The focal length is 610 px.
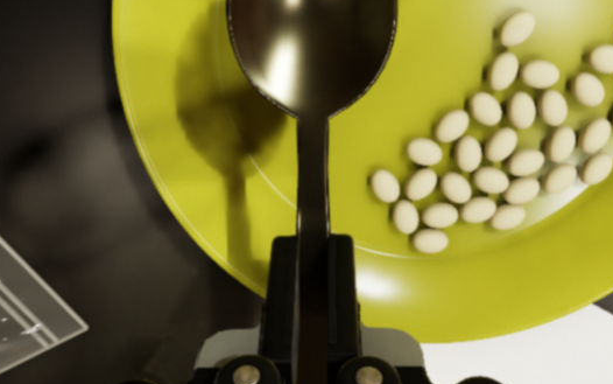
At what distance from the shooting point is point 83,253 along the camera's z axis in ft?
0.711

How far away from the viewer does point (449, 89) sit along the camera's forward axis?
0.189 m

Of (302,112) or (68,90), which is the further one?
(68,90)

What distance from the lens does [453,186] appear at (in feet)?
0.643

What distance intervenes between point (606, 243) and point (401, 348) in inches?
4.33

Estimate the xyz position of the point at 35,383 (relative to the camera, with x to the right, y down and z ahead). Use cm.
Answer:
(-10.3, 7.2, 23.9)

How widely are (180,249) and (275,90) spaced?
0.095m

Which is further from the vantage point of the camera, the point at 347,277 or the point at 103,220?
the point at 103,220

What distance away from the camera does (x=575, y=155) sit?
0.648ft

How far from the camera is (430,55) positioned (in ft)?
0.608

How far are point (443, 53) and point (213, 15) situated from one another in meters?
0.070

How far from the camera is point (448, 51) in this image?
18.5cm

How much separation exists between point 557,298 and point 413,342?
10.0 centimetres

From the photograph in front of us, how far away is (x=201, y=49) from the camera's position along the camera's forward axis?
0.598ft

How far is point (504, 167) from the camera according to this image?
0.654 feet

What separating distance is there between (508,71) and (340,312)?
0.097m

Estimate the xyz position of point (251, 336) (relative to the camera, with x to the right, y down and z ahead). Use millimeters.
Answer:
(-11, 30, 128)

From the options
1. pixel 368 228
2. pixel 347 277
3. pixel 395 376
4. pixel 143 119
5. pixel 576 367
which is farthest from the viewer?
pixel 576 367

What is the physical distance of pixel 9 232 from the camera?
0.701 feet

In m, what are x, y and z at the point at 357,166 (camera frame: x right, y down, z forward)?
(0.017, -0.008, 0.200)

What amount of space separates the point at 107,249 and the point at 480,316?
130 millimetres

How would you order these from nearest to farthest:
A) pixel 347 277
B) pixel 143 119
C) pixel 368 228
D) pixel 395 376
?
1. pixel 395 376
2. pixel 347 277
3. pixel 143 119
4. pixel 368 228
